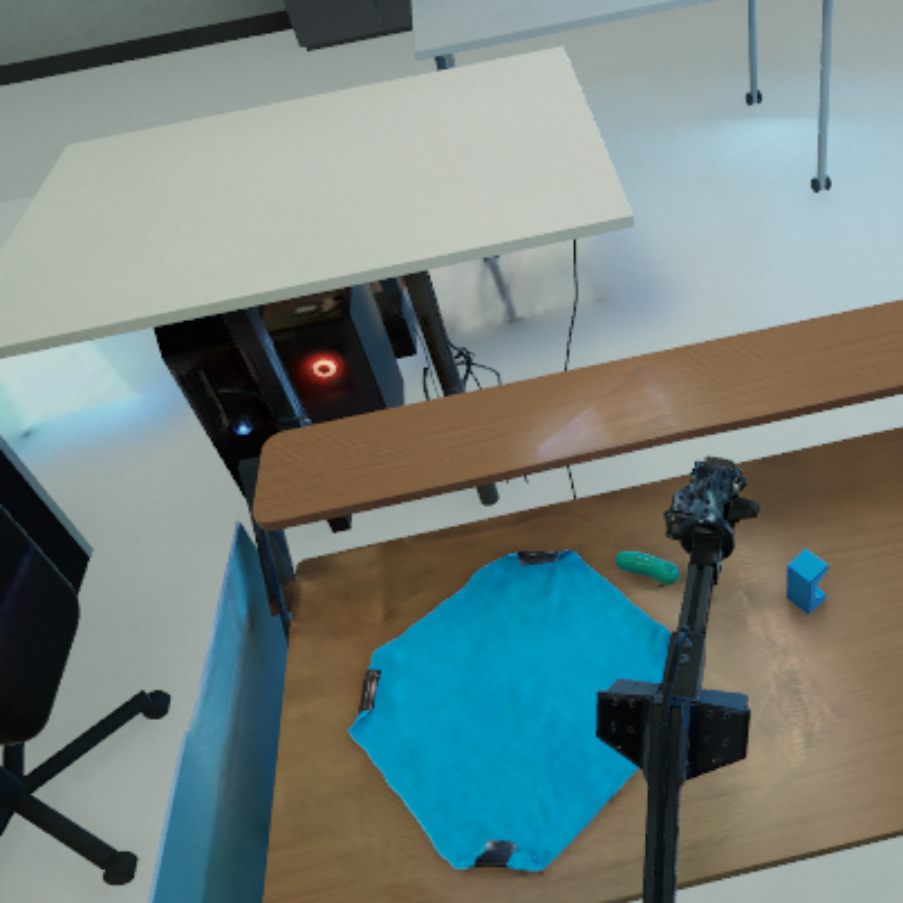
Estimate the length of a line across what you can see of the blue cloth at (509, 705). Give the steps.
Real span ≈ 30.1 cm
Edge pixels: (412, 813), (616, 589)
Span in pixels = √((616 − 412)² + (813 − 589)²) = 303 px
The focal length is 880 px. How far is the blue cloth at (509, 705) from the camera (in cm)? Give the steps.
Depth = focal length × real span ÷ span in pixels = 880 × 30.1 ÷ 303 = 87.4 cm
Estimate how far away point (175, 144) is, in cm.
208.3
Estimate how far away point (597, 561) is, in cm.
102.3
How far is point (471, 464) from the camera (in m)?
0.983
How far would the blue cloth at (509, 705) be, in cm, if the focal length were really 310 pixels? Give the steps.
Depth = focal length × real span ÷ span in pixels = 310 × 30.1 ÷ 303 = 30.8 cm
